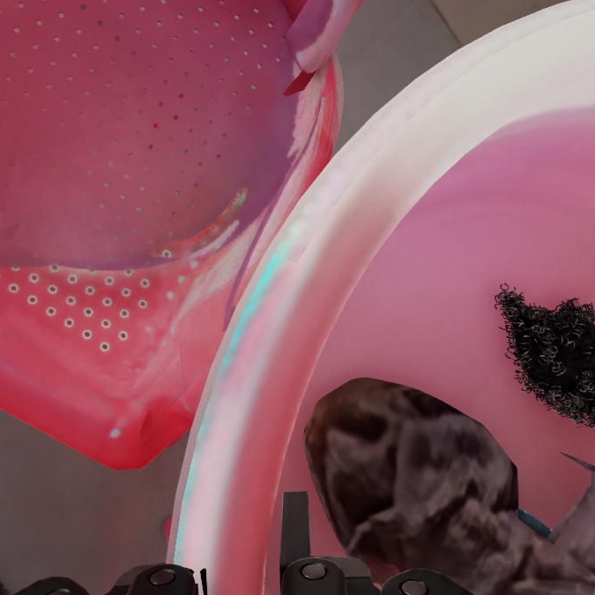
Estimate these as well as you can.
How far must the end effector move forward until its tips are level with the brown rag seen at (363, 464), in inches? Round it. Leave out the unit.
3
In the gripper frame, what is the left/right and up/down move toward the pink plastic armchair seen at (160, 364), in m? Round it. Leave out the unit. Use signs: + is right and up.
(-0.10, -0.02)
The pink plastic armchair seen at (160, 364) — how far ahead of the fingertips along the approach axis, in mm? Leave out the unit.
294
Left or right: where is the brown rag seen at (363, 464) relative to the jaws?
right
